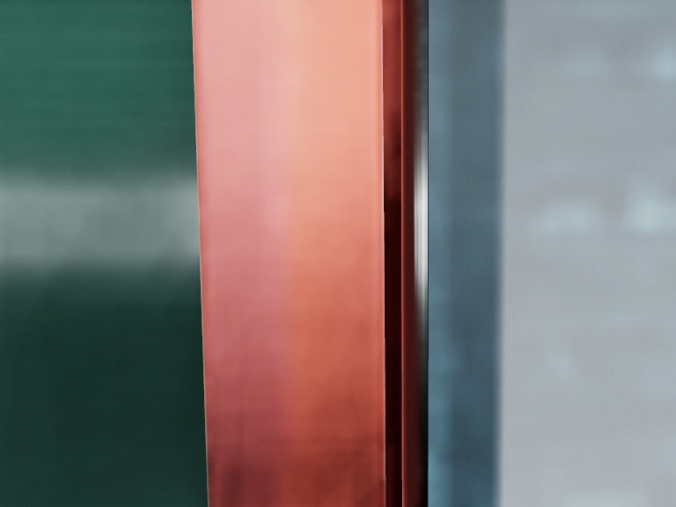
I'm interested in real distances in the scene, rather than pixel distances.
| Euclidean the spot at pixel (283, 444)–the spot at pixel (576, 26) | 2.2 inches. |
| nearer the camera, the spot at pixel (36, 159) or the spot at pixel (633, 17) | The spot at pixel (633, 17). |
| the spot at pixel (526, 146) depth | 3.3 inches. |
